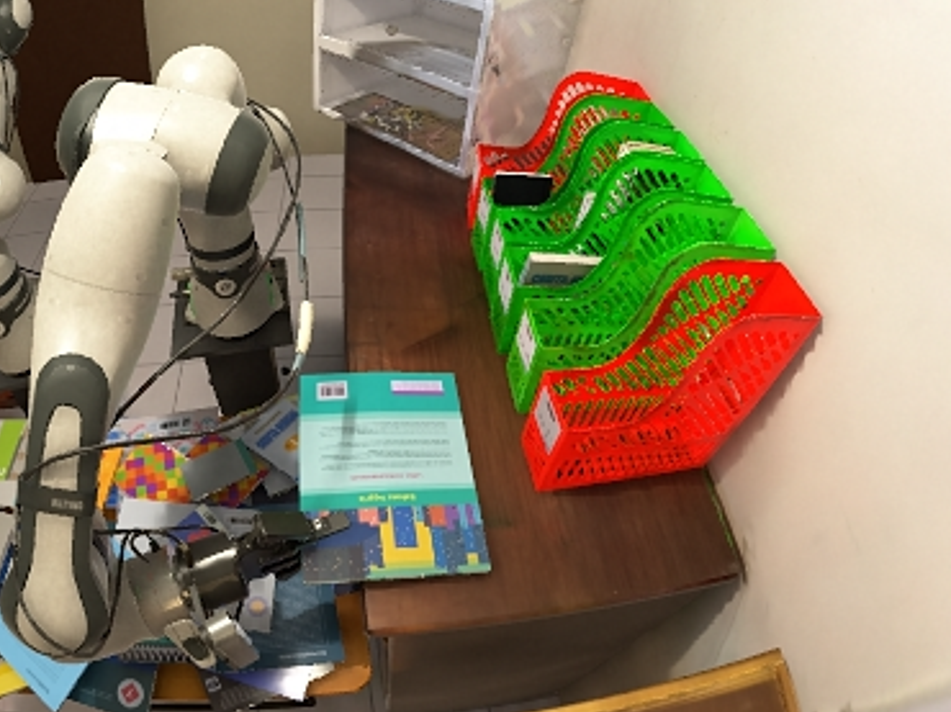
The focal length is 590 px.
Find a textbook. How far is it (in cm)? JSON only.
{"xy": [366, 453], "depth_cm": 65.3}
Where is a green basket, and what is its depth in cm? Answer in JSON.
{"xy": [489, 212], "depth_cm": 83.3}
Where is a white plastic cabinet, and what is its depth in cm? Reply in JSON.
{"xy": [481, 57], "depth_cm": 88.0}
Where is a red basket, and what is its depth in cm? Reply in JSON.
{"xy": [625, 88], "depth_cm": 85.4}
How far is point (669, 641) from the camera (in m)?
0.855
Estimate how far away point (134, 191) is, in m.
0.360
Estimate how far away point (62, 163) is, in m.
0.392
